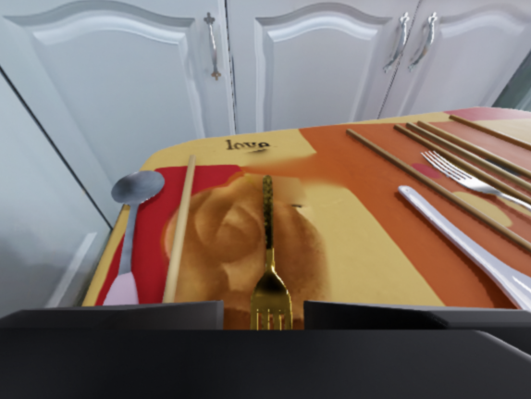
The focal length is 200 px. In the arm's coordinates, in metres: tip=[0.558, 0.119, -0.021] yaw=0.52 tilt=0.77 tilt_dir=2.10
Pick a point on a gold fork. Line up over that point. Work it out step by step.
Gold fork: at (263, 300)
Spot straight below the gripper: (263, 321)
Error right in the picture ~ 0.000 m
Error up in the picture ~ 0.009 m
Picture right, in the arm's axes = (cos(yaw), sin(yaw)) = (cos(0.52), sin(0.52)) = (0.868, 0.497)
Picture up, in the arm's axes = (-sin(yaw), cos(yaw)) = (-0.497, 0.868)
Move = error right * picture right + error up * picture up = 0.000 * (0.868, 0.497) + 0.009 * (-0.497, 0.868) = (-0.004, 0.008) m
Goal = tip + move = (0.558, 0.119) + (-0.004, 0.008) = (0.554, 0.127) m
Length of the move = sqrt((-0.004)**2 + 0.008**2) = 0.009 m
Lined up before moving (within 0.02 m)? 0.009 < 0.02, so yes
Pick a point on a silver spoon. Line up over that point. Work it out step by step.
Silver spoon: at (141, 191)
Spot straight below the gripper: (263, 321)
Error right in the picture ~ -0.107 m
Error up in the picture ~ 0.099 m
Picture right, in the arm's axes = (cos(yaw), sin(yaw)) = (cos(0.52), sin(0.52)) = (0.868, 0.497)
Picture up, in the arm's axes = (-sin(yaw), cos(yaw)) = (-0.497, 0.868)
Move = error right * picture right + error up * picture up = -0.107 * (0.868, 0.497) + 0.099 * (-0.497, 0.868) = (-0.142, 0.033) m
Goal = tip + move = (0.558, 0.119) + (-0.142, 0.033) = (0.416, 0.152) m
Length of the move = sqrt((-0.142)**2 + 0.033**2) = 0.146 m
Lined up before moving (within 0.02 m)? 0.146 >= 0.02, so no
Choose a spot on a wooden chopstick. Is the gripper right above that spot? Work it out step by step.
Wooden chopstick: at (473, 148)
Spot straight below the gripper: (263, 321)
Error right in the picture ~ 0.241 m
Error up in the picture ~ 0.170 m
Picture right, in the arm's axes = (cos(yaw), sin(yaw)) = (cos(0.52), sin(0.52)) = (0.868, 0.497)
Picture up, in the arm's axes = (-sin(yaw), cos(yaw)) = (-0.497, 0.868)
Move = error right * picture right + error up * picture up = 0.241 * (0.868, 0.497) + 0.170 * (-0.497, 0.868) = (0.125, 0.267) m
Goal = tip + move = (0.558, 0.119) + (0.125, 0.267) = (0.683, 0.386) m
Length of the move = sqrt(0.125**2 + 0.267**2) = 0.295 m
Lined up (within 0.02 m)? 0.295 >= 0.02, so no
